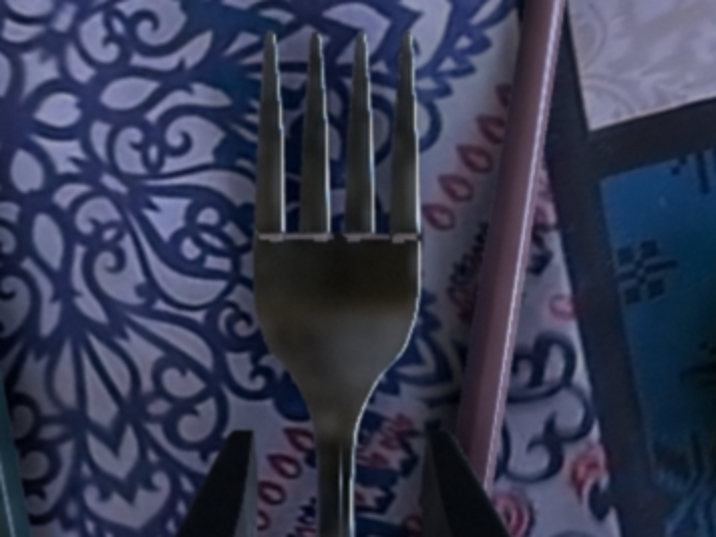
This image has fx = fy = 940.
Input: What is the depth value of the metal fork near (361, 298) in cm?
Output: It's about 14.5 centimetres away.
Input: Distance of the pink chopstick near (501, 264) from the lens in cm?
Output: That's 14.1 centimetres.
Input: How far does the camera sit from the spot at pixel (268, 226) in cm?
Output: Roughly 14.2 centimetres.
